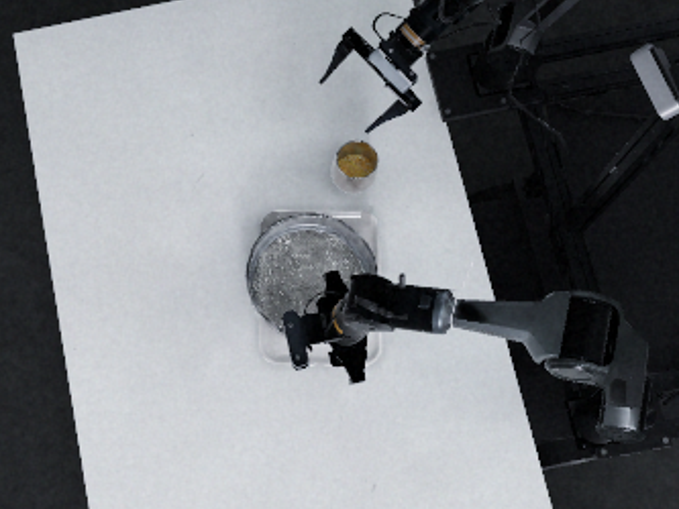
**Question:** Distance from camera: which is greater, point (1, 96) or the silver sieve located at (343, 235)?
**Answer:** Point (1, 96)

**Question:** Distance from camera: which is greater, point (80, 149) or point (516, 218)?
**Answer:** Point (516, 218)

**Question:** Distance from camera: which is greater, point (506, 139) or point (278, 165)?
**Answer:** Point (506, 139)

